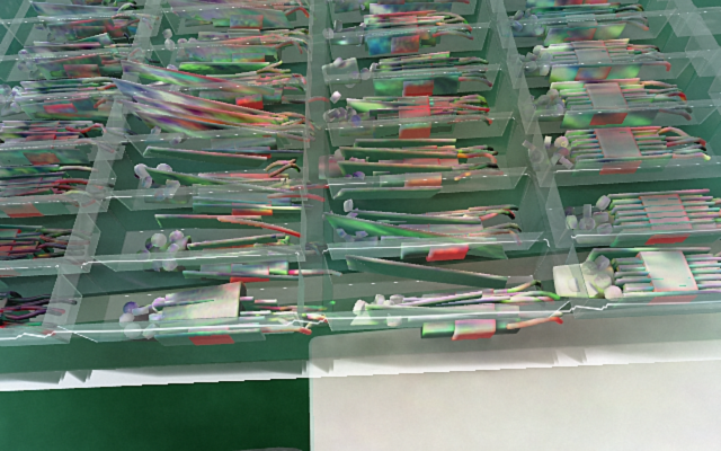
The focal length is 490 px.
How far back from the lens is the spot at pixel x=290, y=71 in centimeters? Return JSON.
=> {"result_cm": 26.8}
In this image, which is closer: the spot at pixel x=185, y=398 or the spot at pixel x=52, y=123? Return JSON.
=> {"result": "spot at pixel x=52, y=123"}
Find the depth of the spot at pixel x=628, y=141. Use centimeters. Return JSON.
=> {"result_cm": 22.4}
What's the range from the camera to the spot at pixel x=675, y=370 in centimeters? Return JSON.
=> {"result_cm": 21.1}
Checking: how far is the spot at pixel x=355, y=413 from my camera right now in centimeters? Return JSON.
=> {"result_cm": 21.0}
